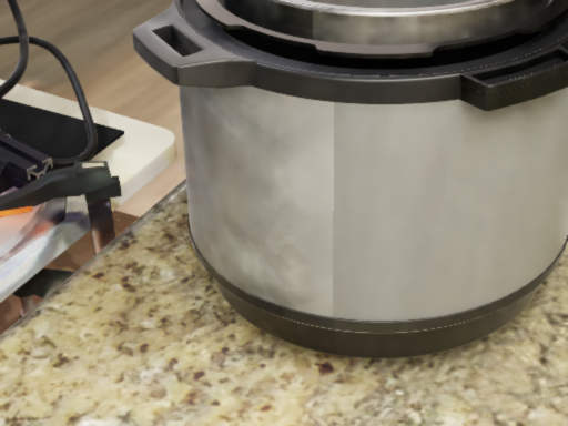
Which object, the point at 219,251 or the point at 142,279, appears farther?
the point at 142,279

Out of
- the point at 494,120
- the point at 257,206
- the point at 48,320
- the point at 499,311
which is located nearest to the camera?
the point at 494,120

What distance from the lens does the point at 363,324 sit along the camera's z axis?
60.9cm

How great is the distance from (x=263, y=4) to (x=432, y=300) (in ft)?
0.592

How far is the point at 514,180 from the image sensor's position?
0.583 meters

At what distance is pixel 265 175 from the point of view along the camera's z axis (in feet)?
1.912

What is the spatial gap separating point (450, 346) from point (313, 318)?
8.5cm

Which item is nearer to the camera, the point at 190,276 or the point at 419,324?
the point at 419,324

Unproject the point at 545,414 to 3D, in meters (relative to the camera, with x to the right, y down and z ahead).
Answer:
(0.143, 0.110, 0.614)

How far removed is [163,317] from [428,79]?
250 millimetres

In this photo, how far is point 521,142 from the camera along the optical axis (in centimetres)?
57.3

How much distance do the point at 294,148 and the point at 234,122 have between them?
1.48 inches

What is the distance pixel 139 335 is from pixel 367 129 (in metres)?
0.217

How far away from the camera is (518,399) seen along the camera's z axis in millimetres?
624

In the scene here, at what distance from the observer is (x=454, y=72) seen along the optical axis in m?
0.536

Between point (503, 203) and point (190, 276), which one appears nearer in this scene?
point (503, 203)

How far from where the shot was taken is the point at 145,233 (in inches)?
30.39

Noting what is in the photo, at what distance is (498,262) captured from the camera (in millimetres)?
607

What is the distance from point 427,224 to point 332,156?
0.063 meters

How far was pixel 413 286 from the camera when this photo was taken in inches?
23.49

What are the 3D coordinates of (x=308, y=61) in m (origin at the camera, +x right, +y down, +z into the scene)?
(0.012, -0.076, 0.560)

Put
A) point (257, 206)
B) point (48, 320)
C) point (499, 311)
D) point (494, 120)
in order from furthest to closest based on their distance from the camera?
1. point (48, 320)
2. point (499, 311)
3. point (257, 206)
4. point (494, 120)

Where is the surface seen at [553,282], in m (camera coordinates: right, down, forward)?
(0.172, 0.044, 0.716)
